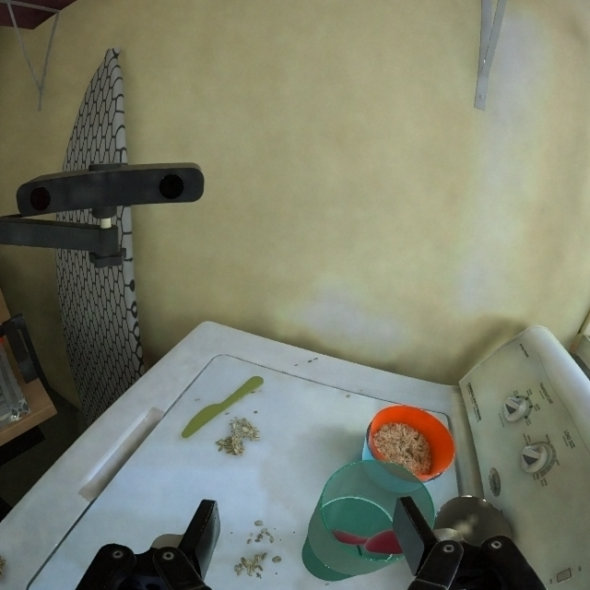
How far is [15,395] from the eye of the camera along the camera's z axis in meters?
0.353

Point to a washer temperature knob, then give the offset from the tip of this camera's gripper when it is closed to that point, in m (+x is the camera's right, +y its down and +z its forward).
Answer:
(510,407), offset (0.308, 0.059, 0.206)

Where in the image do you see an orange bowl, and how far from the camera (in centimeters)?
(432, 434), 35.2 centimeters

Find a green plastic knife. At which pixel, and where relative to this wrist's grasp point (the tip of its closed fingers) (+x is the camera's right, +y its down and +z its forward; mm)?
(248, 386), offset (-79, 38, 322)

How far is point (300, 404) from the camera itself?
1.445ft

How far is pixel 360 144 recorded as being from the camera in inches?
18.22

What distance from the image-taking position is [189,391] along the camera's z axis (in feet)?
1.408

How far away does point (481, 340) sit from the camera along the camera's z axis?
53.4 cm

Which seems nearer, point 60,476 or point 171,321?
point 60,476

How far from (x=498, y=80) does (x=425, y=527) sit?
0.619 meters

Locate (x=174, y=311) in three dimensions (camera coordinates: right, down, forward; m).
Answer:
(-0.309, 0.041, 0.720)

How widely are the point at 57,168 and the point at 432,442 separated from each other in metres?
1.158

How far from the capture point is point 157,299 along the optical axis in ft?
2.370

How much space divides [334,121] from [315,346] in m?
0.458

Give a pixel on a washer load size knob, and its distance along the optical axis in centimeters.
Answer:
(534, 462), 23.8 centimeters

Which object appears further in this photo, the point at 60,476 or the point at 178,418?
the point at 178,418

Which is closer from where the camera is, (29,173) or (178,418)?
(178,418)

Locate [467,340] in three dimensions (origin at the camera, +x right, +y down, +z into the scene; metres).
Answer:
(0.361, 0.095, 0.543)

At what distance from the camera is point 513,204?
1.378 ft

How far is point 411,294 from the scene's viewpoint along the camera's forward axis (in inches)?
21.34

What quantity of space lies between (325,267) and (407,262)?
0.157 metres
